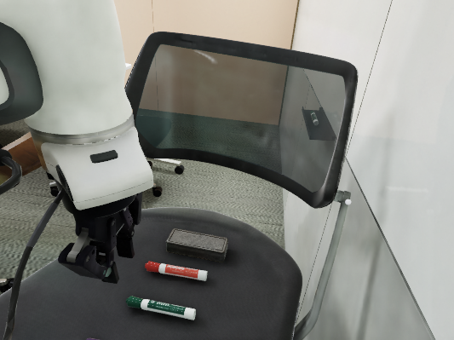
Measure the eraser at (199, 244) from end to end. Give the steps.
Real size ≈ 12.8 cm
Endpoints: (167, 239), (226, 250)
Apparent size = sqrt((226 - 167)^2 + (250 - 239)^2) = 60 px
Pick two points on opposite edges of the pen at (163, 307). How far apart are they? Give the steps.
Real size ≈ 9.4 cm
Endpoints: (141, 303), (195, 314)
Apparent size = sqrt((195 - 141)^2 + (314 - 303)^2) = 55 px
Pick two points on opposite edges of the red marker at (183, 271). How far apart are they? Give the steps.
Real size ≈ 9.3 cm
Endpoints: (159, 267), (206, 276)
Apparent size = sqrt((206 - 159)^2 + (276 - 267)^2) = 48 px
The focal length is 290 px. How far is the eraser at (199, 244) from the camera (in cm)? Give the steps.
Distance = focal length * real size / apparent size = 290 * 12.8 / 60 = 61.9 cm
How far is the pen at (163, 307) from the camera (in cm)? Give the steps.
Distance = focal length * real size / apparent size = 290 * 9.4 / 55 = 49.6 cm
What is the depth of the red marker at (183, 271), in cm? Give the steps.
Distance = focal length * real size / apparent size = 290 * 9.3 / 48 = 56.2 cm
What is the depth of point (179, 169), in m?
2.29
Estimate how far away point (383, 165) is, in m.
0.54
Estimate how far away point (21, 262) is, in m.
0.22
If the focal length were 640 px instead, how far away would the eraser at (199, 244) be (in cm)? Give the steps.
Distance = focal length * real size / apparent size = 640 * 12.8 / 60 = 136.5 cm
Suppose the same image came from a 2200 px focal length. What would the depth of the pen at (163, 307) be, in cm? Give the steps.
Distance = focal length * real size / apparent size = 2200 * 9.4 / 55 = 376.0 cm
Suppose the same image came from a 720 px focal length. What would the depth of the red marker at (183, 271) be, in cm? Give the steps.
Distance = focal length * real size / apparent size = 720 * 9.3 / 48 = 139.5 cm
